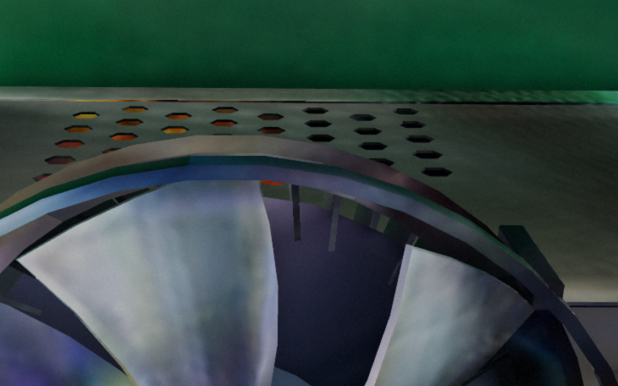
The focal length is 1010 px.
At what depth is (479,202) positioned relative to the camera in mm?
260

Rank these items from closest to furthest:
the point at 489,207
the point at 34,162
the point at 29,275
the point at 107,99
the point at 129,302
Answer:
the point at 129,302, the point at 29,275, the point at 489,207, the point at 34,162, the point at 107,99

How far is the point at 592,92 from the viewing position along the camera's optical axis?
1.212ft

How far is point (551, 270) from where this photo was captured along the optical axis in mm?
108

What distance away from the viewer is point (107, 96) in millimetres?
350

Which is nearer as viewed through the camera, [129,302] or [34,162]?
[129,302]

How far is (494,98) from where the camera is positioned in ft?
1.177

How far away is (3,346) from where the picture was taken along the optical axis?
4.38 inches

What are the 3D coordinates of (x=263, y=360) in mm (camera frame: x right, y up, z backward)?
(-5, -19, -114)

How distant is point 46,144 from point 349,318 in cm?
19.3

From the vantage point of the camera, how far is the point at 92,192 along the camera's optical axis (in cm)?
9.6

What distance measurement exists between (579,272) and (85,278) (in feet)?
0.482

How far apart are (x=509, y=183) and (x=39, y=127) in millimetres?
144

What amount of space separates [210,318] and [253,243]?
0.033ft

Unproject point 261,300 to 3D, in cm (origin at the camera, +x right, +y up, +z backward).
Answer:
(-0.5, -1.2, -11.2)

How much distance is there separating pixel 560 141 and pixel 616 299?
0.363 feet

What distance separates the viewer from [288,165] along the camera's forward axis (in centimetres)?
9.8

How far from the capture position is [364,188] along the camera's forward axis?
98mm

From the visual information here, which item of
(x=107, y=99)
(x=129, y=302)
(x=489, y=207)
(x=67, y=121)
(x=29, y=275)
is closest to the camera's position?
(x=129, y=302)

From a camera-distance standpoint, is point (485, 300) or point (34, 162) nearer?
point (485, 300)

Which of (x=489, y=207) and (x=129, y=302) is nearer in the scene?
(x=129, y=302)

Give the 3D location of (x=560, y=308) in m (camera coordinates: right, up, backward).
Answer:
(0.025, -0.012, -0.103)

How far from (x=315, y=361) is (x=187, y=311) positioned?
0.095ft
